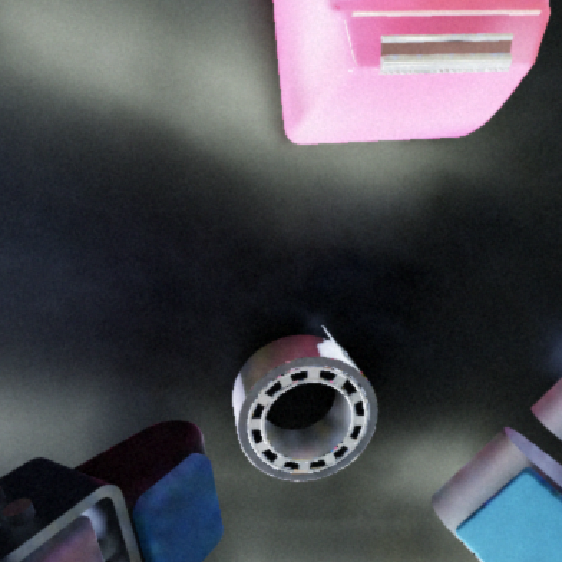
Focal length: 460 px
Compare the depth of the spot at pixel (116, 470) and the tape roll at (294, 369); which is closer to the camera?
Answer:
The nearer one is the spot at pixel (116, 470).
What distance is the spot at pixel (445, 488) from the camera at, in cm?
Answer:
Around 10.4 centimeters.
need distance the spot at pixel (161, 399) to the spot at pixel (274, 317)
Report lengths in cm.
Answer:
Just about 4.2 centimeters.
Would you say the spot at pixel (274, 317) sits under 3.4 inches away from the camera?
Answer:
no
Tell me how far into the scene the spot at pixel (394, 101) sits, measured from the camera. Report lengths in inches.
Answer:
Roughly 4.1 inches from the viewpoint.
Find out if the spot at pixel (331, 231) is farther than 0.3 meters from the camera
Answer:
no
